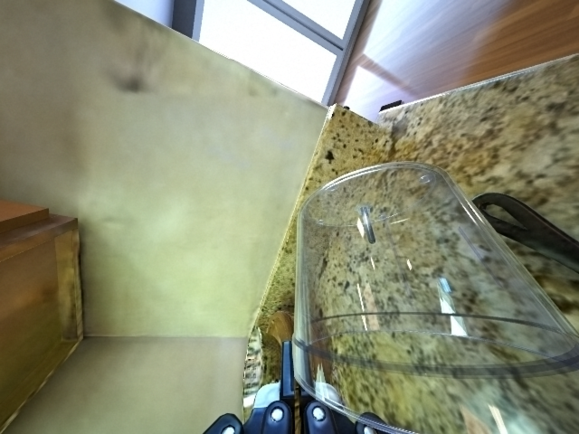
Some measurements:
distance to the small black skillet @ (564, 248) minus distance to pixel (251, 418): 31 millimeters
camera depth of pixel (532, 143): 144 millimeters
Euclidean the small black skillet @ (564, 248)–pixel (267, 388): 191 millimeters
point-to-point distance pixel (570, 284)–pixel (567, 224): 42 millimeters
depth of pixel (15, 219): 232 millimeters
